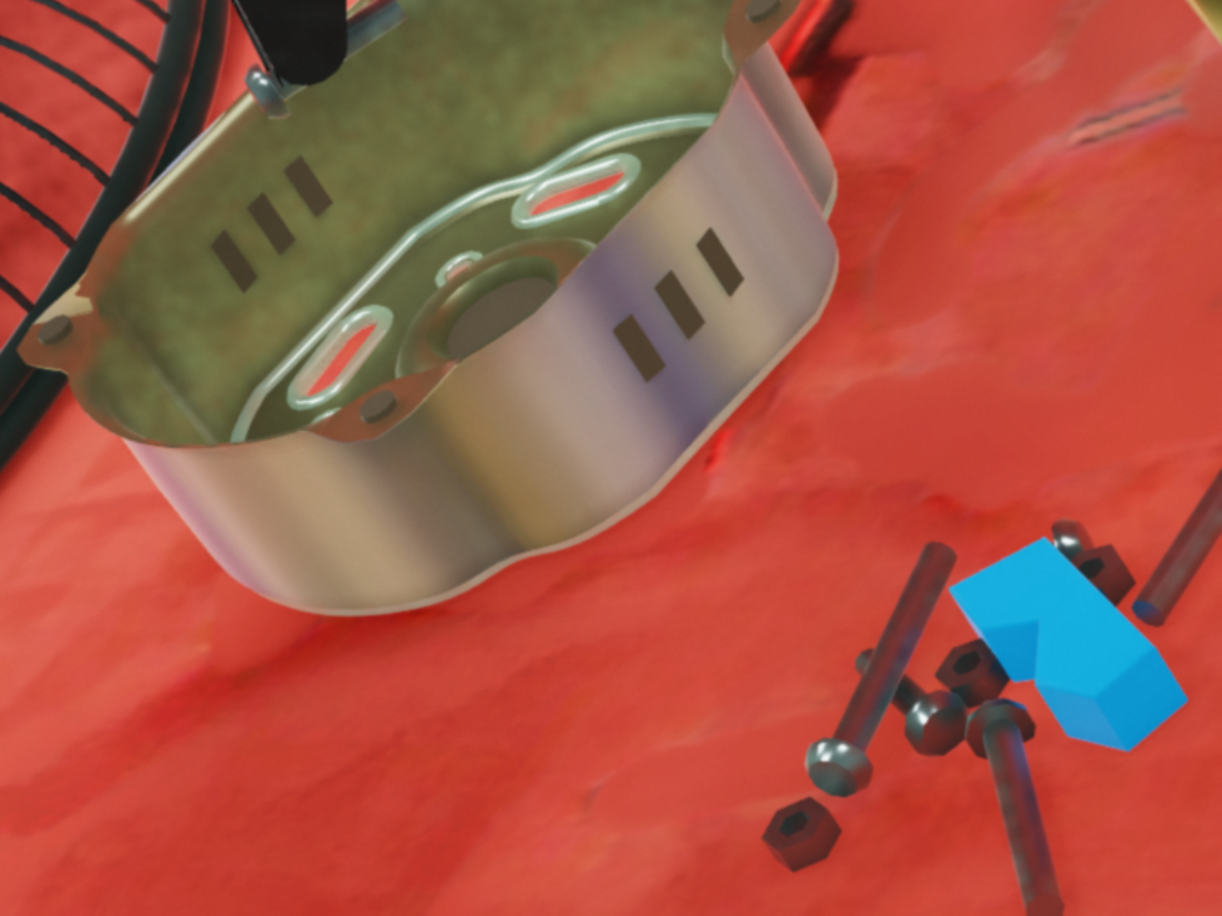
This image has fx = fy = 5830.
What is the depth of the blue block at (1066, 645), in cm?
53.5
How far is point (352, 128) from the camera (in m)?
0.645
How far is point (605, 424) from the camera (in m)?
0.578
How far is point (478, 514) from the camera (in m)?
0.584
